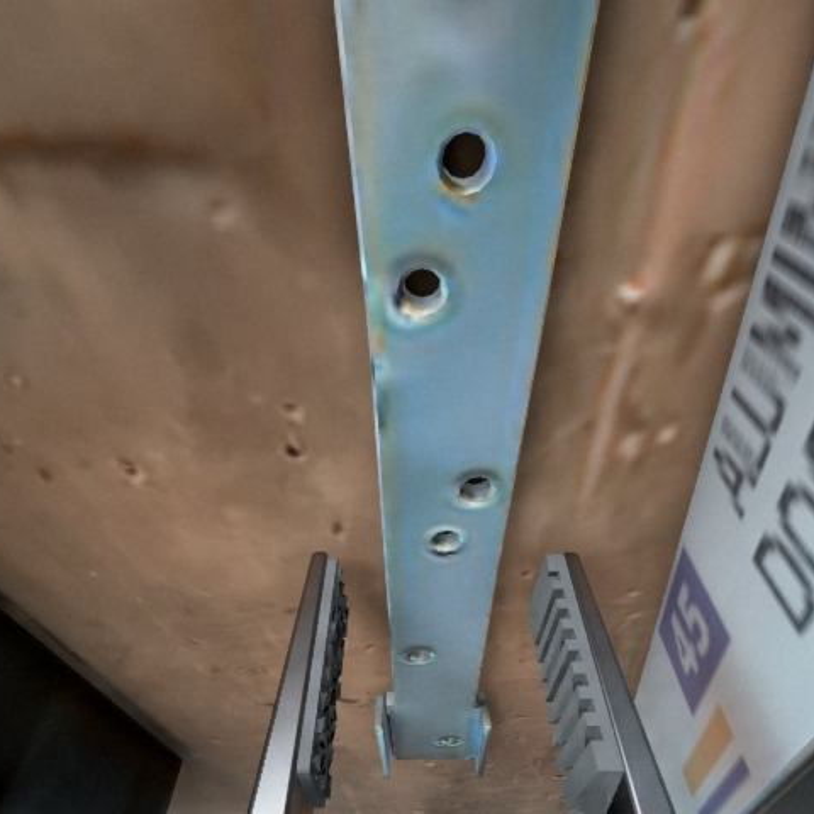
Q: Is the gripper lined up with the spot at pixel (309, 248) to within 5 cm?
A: No
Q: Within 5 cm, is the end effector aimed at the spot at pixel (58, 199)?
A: No
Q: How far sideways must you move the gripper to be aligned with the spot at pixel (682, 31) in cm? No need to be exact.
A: Right by 2 cm
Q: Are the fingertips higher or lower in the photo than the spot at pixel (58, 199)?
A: Lower
